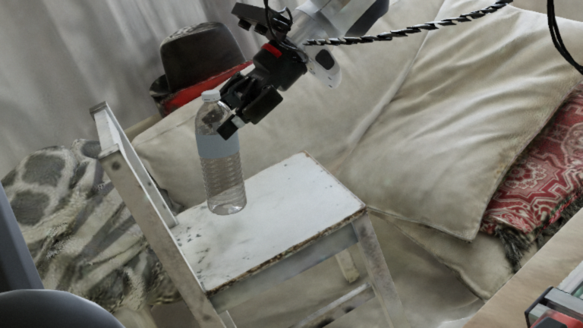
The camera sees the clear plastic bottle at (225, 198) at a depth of 99.2 cm.
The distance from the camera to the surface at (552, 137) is 120.6 cm.
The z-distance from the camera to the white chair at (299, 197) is 102.9 cm.
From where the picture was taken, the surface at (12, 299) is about 12.8 cm away.
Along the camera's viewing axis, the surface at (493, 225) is 110.1 cm out.
